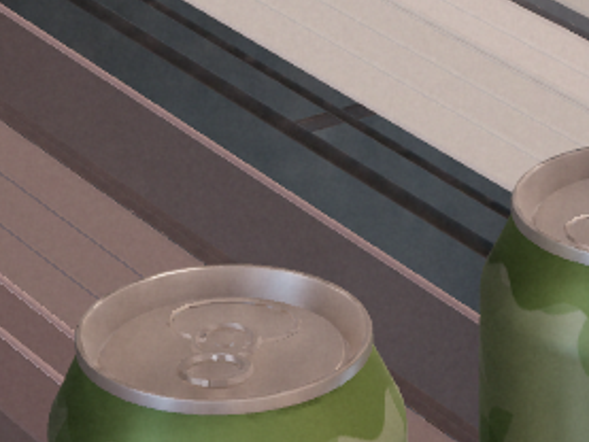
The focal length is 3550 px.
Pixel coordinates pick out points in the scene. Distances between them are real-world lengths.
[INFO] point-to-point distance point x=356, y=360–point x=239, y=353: 2.2 centimetres
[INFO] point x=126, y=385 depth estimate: 62.4 centimetres
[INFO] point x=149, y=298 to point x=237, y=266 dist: 1.8 centimetres
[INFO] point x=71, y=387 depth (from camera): 64.1 centimetres
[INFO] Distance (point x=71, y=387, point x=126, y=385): 2.0 centimetres
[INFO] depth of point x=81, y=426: 63.4 centimetres
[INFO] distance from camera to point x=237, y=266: 66.6 centimetres
